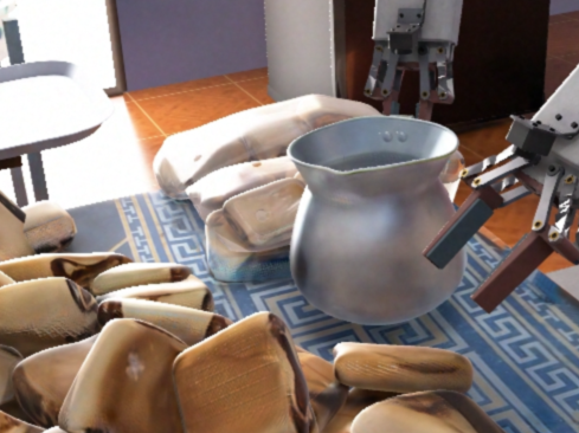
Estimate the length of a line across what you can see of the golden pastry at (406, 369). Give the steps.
Real size ≈ 11.4 cm
Endpoints: (333, 365), (473, 373)
Size in pixels = √((473 - 333)² + (373 - 365)²) = 140 px
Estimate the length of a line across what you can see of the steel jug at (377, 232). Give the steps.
Real size ≈ 21.1 cm
Endpoints: (372, 116), (381, 325)
Size in pixels = √((381 - 372)² + (325 - 116)²) = 209 px
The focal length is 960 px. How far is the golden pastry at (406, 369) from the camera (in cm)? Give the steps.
Depth = focal length × real size / size in pixels = 960 × 11.4 / 140 = 78.2 cm
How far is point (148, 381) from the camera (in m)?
0.688
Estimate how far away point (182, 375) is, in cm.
68.5
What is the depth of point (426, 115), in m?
0.979
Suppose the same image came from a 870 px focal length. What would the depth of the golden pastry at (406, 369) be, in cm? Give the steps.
Depth = focal length × real size / size in pixels = 870 × 11.4 / 140 = 70.8 cm
